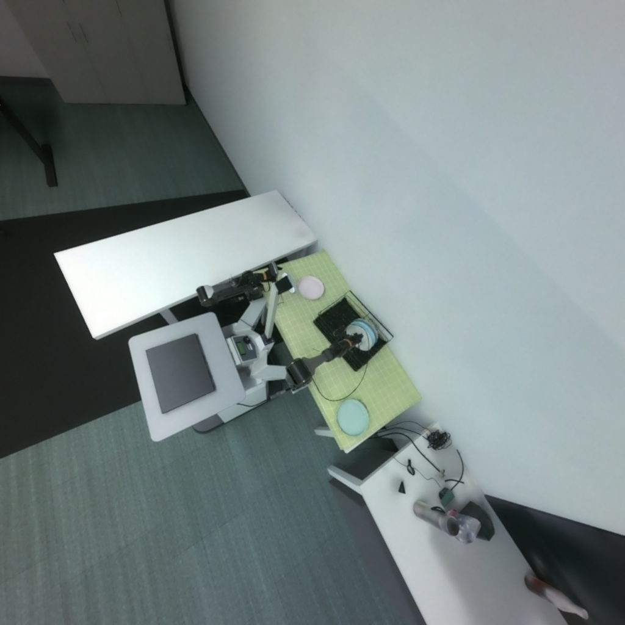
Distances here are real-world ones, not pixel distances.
Next, the distance between point (140,576) and point (285,471). 3.1 feet
Taking the dark gray rectangular slab located at (188,370) as the closer one, how much farther is the pink plate located at (314,285)? 1.6 feet
Which is closer: the steel flask located at (440,520), point (223,441)? the steel flask located at (440,520)
Point (276,396) closer than point (285,471)? True or false? true
What's the length of the vector from the pink plate located at (314,285) to point (399,448)? 4.9 feet
Point (212,382) closer than point (399,448)? True or false? true
I need to know: is the pale green plate located at (347,411) over 9.4 feet from the camera? True or false? false
depth from camera for point (140,576) 4.4 feet
